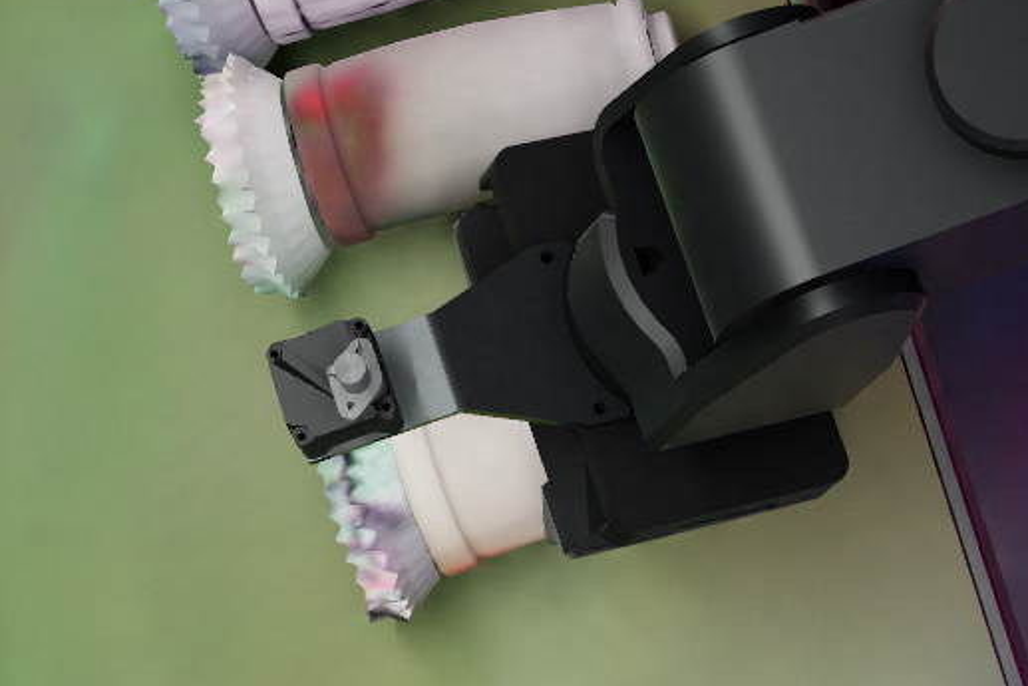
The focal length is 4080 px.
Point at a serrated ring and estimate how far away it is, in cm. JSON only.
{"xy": [372, 490], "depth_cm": 105.9}
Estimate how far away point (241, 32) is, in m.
1.109
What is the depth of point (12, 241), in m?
1.158
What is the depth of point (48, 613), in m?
1.136
